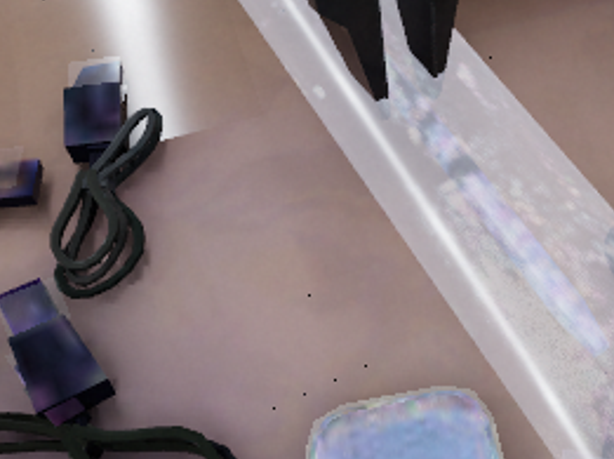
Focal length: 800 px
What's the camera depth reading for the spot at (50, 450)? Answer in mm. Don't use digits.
one hundred eighty millimetres

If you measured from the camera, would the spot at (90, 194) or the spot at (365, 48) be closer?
the spot at (365, 48)

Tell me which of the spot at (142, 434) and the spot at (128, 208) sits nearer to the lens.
the spot at (142, 434)

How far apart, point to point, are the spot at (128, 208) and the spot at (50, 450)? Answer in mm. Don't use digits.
sixty-four millimetres

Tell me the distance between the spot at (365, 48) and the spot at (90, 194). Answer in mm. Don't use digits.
eighty-seven millimetres

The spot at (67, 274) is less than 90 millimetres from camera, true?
nope

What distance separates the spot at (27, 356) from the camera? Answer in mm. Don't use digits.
one hundred eighty-nine millimetres

